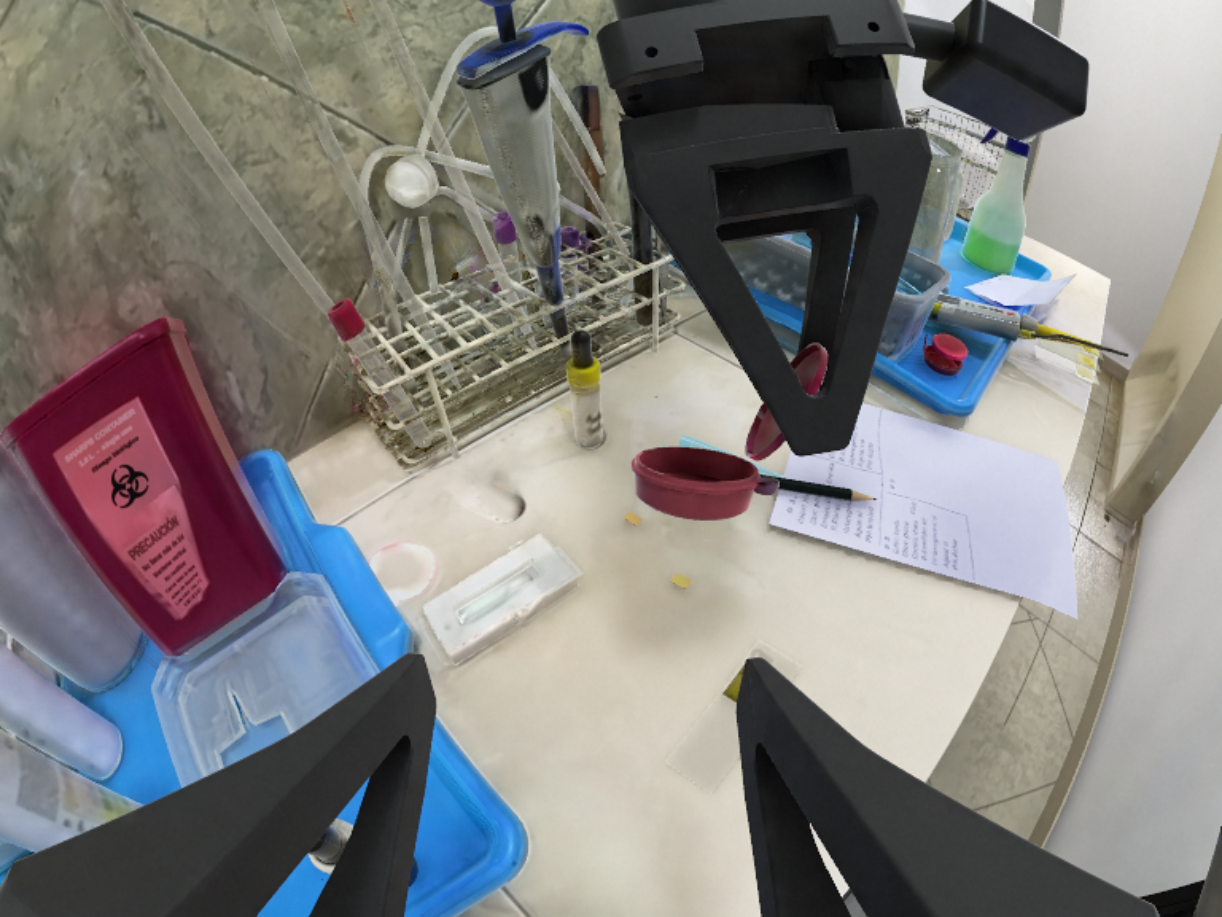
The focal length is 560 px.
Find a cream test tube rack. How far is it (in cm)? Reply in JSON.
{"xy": [374, 398], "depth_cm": 33.1}
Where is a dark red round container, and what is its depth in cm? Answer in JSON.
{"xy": [661, 489], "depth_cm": 14.9}
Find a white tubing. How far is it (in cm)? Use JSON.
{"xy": [411, 175], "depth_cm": 29.1}
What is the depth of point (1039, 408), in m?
0.37
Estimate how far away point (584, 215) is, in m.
0.39
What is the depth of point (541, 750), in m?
0.22
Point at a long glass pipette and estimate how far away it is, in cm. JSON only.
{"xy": [470, 210], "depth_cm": 30.9}
